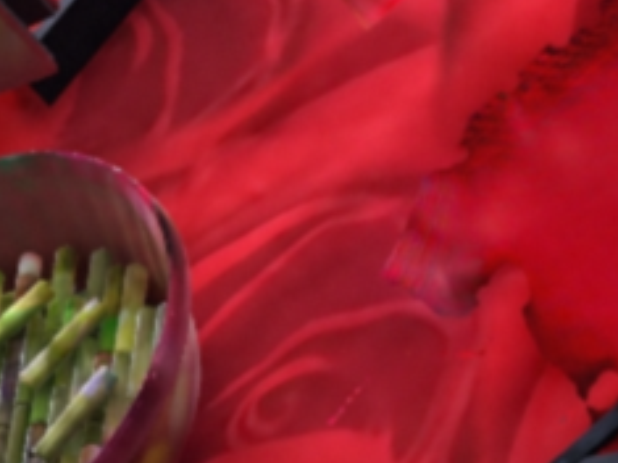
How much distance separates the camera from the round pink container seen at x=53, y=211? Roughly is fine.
1.2 meters
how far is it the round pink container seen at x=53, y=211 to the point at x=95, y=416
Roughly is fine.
0.1 meters
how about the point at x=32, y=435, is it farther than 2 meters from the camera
no
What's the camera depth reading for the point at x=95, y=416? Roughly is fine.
1.2 meters
